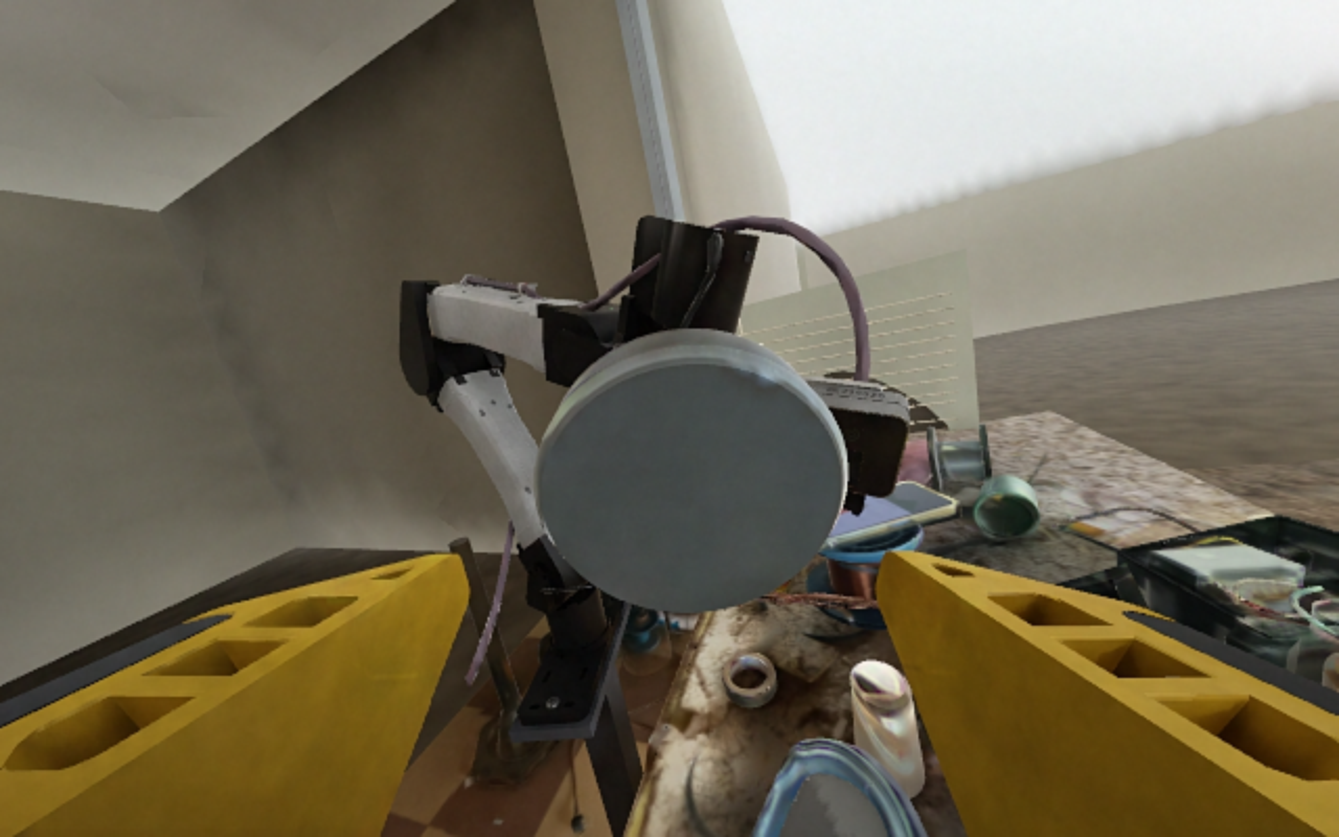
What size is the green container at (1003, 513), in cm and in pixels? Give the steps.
True size ≈ 8.2 cm
Edge pixels: (1006, 475), (1006, 537)
Size in the image = 537 − 475 = 62 px
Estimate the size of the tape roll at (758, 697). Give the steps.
True size ≈ 4.7 cm
Edge pixels: (749, 652), (749, 706)
Size in the image = 706 − 652 = 54 px
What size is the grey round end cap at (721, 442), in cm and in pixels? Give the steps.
True size ≈ 7.7 cm
Edge pixels: (586, 578), (794, 369)
Size in the image = √((794 − 586)² + (578 − 369)²) = 295 px
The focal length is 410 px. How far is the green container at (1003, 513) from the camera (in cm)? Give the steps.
Distance = focal length × true size / size in the image = 410 × 8.2 / 62 = 54.2 cm
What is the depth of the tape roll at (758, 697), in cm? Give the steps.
Distance = focal length × true size / size in the image = 410 × 4.7 / 54 = 35.7 cm
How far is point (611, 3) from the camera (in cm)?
118.8
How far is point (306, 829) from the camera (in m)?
0.06
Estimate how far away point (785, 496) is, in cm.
10.0
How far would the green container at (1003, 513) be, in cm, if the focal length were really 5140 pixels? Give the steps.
Distance = focal length × true size / size in the image = 5140 × 8.2 / 62 = 679.8 cm
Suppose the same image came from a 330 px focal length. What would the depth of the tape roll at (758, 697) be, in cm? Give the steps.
Distance = focal length × true size / size in the image = 330 × 4.7 / 54 = 28.7 cm
